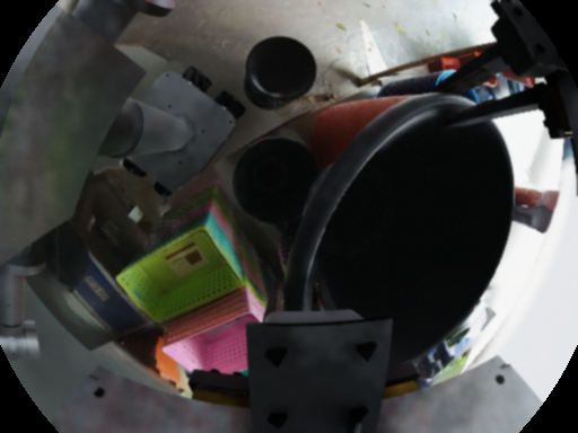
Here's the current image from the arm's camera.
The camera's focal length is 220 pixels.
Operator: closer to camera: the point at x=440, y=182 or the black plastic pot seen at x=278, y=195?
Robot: The point at x=440, y=182.
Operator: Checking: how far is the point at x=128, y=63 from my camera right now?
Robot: 0.178 m.
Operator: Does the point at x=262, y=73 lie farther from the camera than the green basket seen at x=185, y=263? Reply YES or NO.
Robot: YES.
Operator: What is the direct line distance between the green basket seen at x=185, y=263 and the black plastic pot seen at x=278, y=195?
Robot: 0.502 m.
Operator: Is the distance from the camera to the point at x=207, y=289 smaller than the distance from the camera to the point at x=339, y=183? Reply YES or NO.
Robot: NO.
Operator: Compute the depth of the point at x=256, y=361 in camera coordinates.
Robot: 0.033 m.
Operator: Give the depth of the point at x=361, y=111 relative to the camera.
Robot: 0.461 m.
